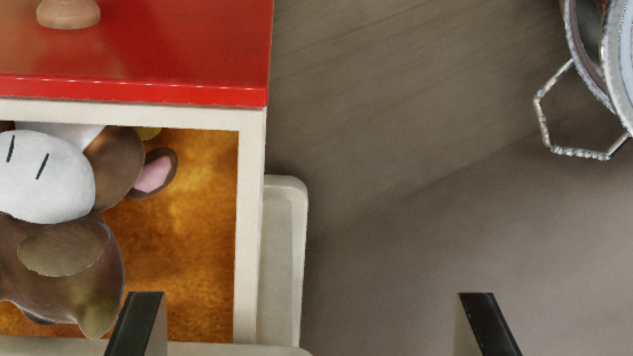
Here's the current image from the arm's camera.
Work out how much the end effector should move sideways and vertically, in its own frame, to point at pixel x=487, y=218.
Aligning the claw with pixel x=487, y=218 in the gripper's own frame takes 72 millimeters right and 36 millimeters down.
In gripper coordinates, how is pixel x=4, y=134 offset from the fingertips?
Roughly 73 millimeters left, 30 millimeters up and 34 millimeters forward.
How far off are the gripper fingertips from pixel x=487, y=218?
That's about 166 millimeters.
